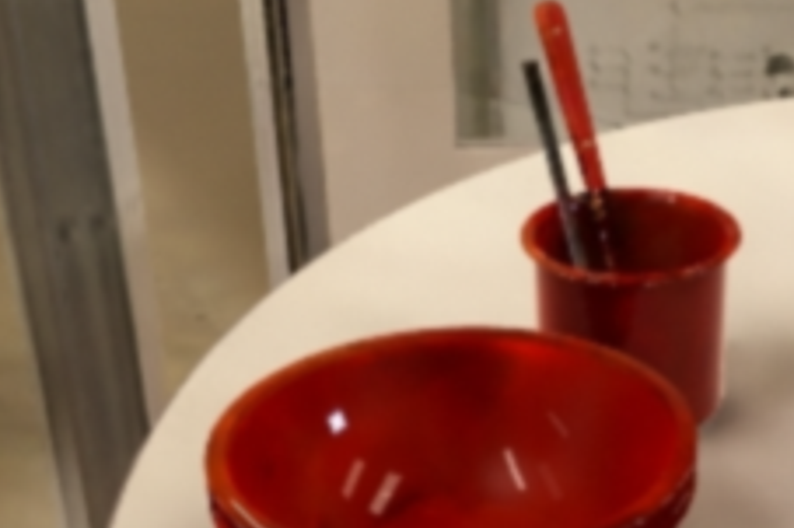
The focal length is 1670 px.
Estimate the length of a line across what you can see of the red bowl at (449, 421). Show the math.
True span ≈ 16.1 cm
Edge pixels: (207, 452), (696, 452)
Span in the image = 696 - 207 = 489 px
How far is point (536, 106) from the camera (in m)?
0.709
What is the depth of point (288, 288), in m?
0.818
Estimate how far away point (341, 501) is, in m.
0.600
